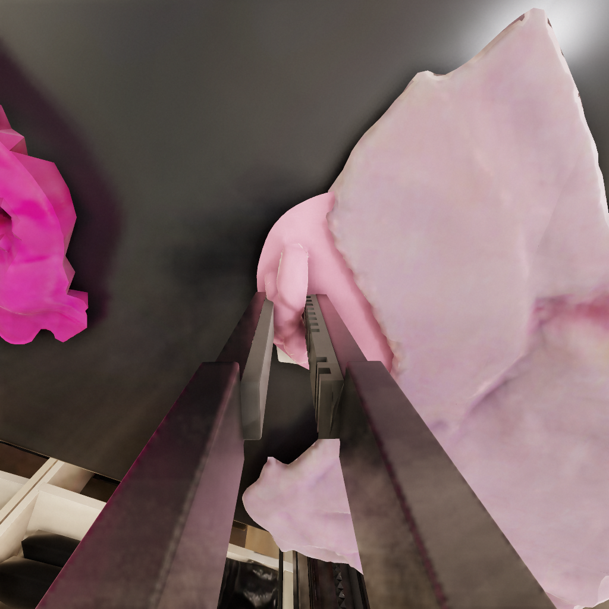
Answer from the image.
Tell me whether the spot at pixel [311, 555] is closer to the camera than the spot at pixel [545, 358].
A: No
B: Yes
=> A: No
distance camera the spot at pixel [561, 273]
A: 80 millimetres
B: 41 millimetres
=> A: 80 millimetres
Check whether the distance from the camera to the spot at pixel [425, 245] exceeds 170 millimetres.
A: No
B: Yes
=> A: No
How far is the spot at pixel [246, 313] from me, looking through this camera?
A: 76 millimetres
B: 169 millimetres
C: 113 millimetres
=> A: 76 millimetres
